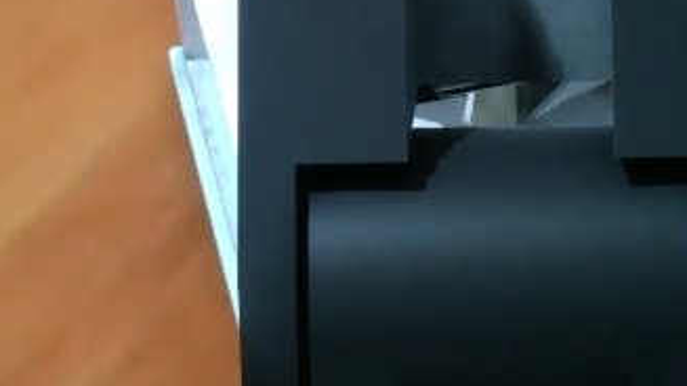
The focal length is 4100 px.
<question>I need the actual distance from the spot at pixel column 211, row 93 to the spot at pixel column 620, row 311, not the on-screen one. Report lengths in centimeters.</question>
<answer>52.8 cm.</answer>
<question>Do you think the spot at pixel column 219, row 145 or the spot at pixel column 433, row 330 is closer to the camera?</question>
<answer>The spot at pixel column 433, row 330.</answer>
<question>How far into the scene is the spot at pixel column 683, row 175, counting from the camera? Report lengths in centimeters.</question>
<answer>69.6 cm.</answer>
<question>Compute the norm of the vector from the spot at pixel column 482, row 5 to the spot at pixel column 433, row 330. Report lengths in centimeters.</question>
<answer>7.5 cm.</answer>
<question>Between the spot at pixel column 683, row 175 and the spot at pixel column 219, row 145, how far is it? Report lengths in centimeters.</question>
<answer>50.5 cm.</answer>
